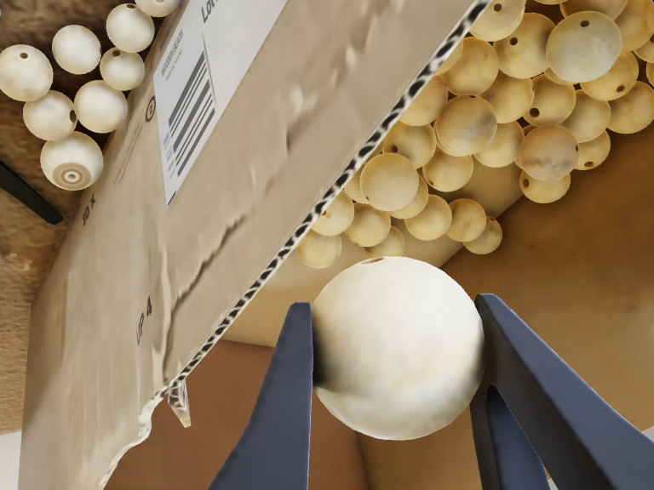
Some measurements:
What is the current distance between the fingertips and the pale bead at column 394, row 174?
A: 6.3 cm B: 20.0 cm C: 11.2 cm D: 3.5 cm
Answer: B
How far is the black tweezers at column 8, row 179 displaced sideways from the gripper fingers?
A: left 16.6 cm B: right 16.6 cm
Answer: A
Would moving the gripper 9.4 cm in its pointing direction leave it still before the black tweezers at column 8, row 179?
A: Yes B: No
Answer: A
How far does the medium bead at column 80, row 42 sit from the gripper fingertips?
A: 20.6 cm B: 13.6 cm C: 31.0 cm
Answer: A
